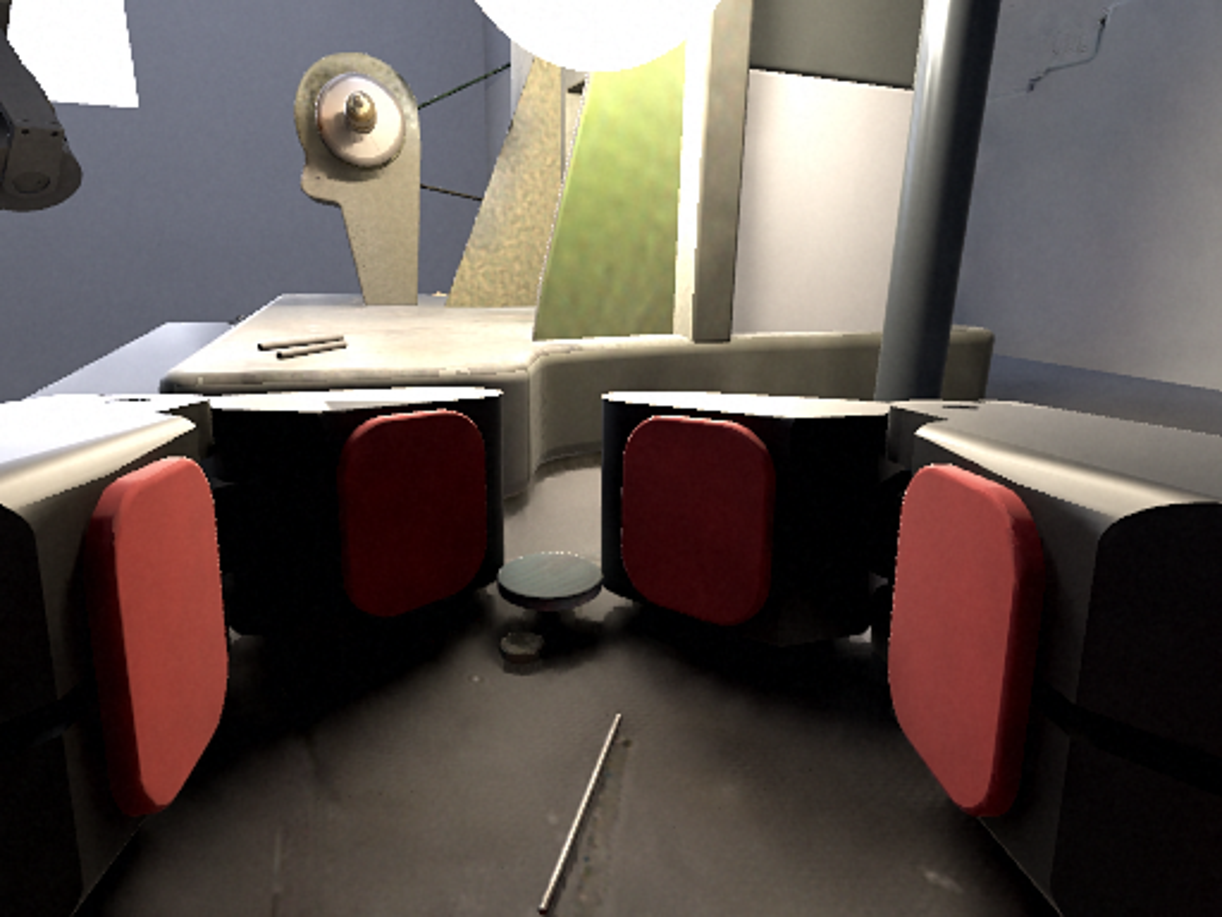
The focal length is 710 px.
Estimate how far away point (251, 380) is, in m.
0.170
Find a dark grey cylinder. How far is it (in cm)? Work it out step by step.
Location: (967, 51)
Opposite edges: (900, 195), (968, 205)
Size in the image = sqrt((968 - 900)^2 + (205 - 195)^2) = 69 px
Actual size: about 1.9 cm
Depth = focal length * actual size / size in the image = 710 * 1.9 / 69 = 19.6 cm
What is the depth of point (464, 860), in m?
0.089
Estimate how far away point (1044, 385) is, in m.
0.436
